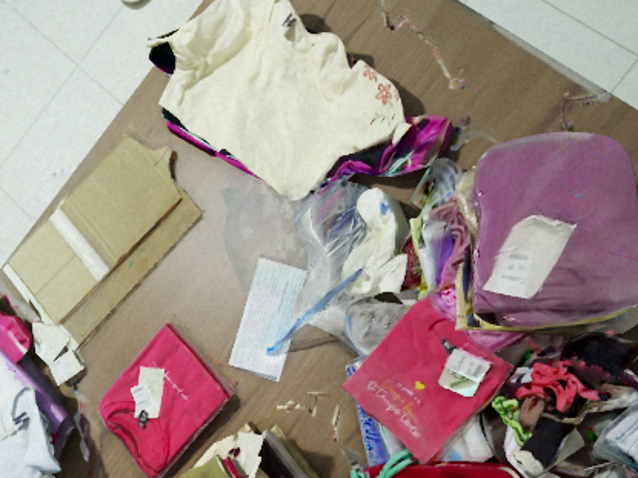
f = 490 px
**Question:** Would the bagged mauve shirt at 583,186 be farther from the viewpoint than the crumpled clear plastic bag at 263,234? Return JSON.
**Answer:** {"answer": false}

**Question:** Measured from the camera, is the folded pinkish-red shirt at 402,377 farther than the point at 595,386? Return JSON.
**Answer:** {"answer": true}

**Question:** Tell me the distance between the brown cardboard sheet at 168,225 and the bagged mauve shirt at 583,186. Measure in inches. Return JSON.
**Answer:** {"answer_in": 30.2}

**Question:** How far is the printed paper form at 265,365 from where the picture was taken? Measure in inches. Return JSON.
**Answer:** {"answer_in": 36.3}

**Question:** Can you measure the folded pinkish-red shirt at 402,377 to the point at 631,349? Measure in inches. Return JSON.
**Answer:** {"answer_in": 13.5}

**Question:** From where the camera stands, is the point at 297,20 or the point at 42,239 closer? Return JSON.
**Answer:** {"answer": "point at 297,20"}

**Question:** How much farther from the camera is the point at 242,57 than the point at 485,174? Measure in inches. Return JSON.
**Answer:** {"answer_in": 12.6}

